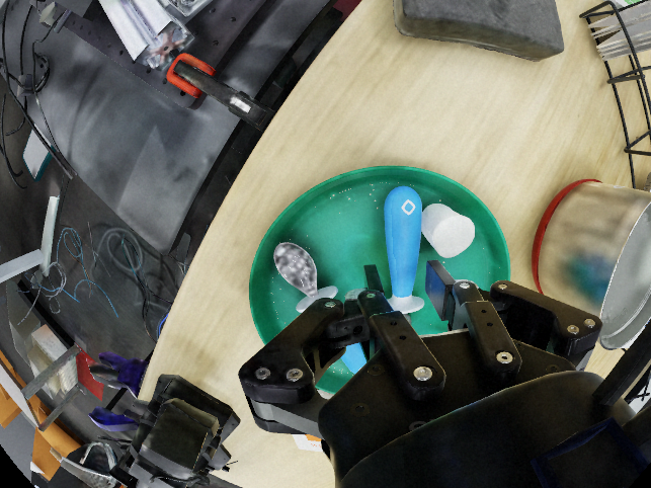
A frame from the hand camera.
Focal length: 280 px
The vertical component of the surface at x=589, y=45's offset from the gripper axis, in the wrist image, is 19.2 cm up.
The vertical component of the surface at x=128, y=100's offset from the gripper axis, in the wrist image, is 13.9 cm up.
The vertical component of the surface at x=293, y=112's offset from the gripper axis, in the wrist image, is 10.1 cm up.
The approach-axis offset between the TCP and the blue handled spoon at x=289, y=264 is 1.6 cm.
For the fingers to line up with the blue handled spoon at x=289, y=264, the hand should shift 7.2 cm to the left.
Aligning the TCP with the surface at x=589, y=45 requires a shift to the right.
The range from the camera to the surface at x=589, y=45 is 14.7 cm.
